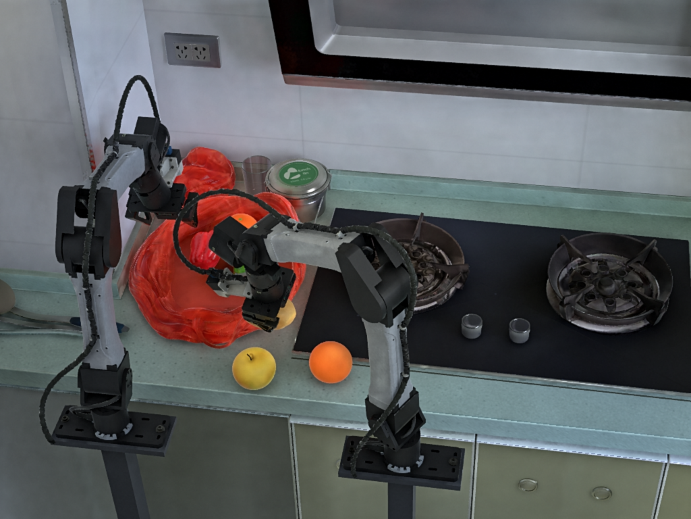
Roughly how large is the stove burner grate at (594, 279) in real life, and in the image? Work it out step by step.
Physical size ≈ 23.9 cm
Endpoints: (548, 279), (672, 279)
Size in pixels = 672 − 548 = 124 px
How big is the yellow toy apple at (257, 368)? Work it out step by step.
Physical size ≈ 8.0 cm
Endpoints: (232, 368), (275, 368)
Size in pixels = 275 − 232 = 43 px
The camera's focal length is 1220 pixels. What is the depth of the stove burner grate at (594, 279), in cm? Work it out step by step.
Depth = focal length × physical size ÷ size in pixels = 1220 × 23.9 ÷ 124 = 235.1 cm
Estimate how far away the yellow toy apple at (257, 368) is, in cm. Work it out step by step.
Depth = focal length × physical size ÷ size in pixels = 1220 × 8.0 ÷ 43 = 227.0 cm
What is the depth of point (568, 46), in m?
2.31
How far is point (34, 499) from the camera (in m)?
2.59
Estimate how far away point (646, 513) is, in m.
2.30
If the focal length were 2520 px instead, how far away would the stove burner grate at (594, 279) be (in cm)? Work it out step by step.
Depth = focal length × physical size ÷ size in pixels = 2520 × 23.9 ÷ 124 = 485.7 cm
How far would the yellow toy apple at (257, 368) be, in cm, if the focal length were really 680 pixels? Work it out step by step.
Depth = focal length × physical size ÷ size in pixels = 680 × 8.0 ÷ 43 = 126.5 cm
